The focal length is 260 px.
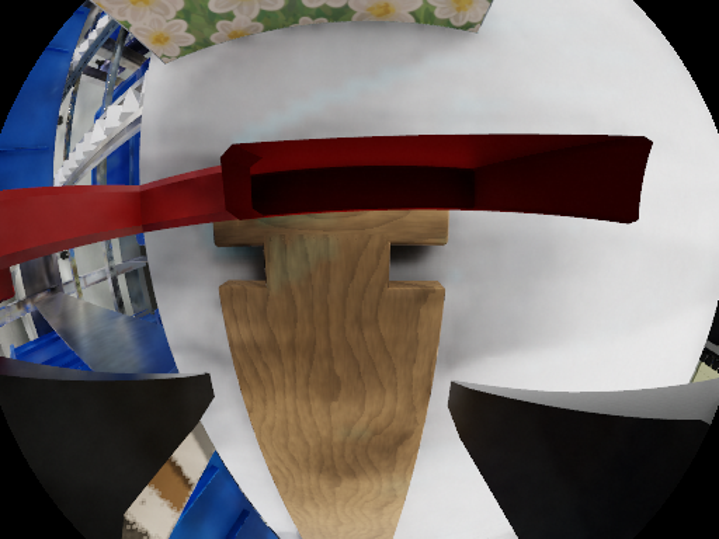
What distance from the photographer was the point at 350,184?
0.095ft

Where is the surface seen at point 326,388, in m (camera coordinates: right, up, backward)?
(-0.011, -0.040, -0.083)

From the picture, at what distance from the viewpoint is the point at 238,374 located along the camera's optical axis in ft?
0.270

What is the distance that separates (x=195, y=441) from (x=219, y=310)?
0.085 metres

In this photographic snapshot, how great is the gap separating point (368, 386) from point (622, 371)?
164mm

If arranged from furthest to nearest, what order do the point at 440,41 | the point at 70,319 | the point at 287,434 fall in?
the point at 70,319 → the point at 287,434 → the point at 440,41

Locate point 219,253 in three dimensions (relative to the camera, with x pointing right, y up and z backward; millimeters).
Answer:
(-47, 5, -81)

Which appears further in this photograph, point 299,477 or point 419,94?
point 299,477

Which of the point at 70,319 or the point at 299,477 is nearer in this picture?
the point at 299,477

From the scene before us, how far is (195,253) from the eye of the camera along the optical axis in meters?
0.081

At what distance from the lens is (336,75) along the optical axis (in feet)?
0.219

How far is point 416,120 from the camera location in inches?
2.77

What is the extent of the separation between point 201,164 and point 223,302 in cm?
4.7

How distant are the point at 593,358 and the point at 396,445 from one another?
108 mm

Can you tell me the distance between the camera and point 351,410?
0.086 meters

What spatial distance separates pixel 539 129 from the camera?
0.069 m

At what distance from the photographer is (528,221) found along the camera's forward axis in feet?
0.254
